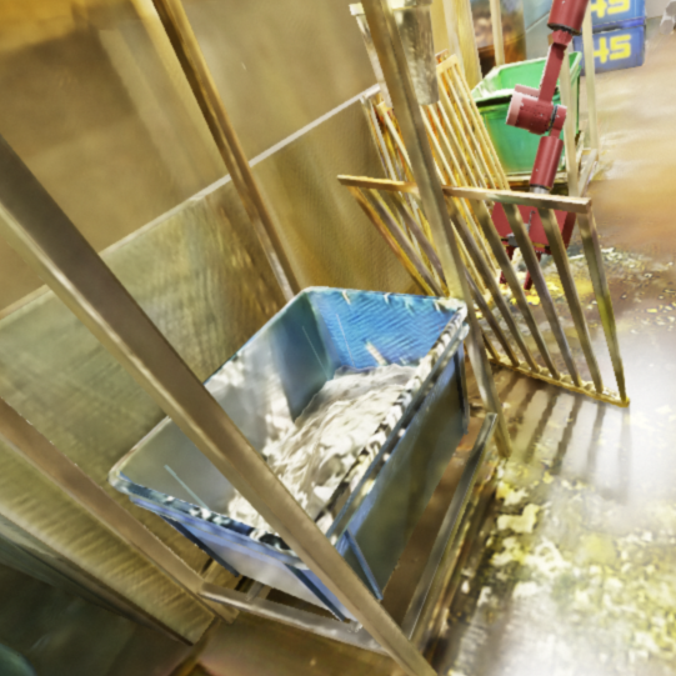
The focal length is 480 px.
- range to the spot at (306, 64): 114 centimeters
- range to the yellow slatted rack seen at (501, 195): 65 centimeters
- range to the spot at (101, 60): 82 centimeters
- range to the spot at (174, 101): 90 centimeters
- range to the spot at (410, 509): 73 centimeters
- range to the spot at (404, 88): 65 centimeters
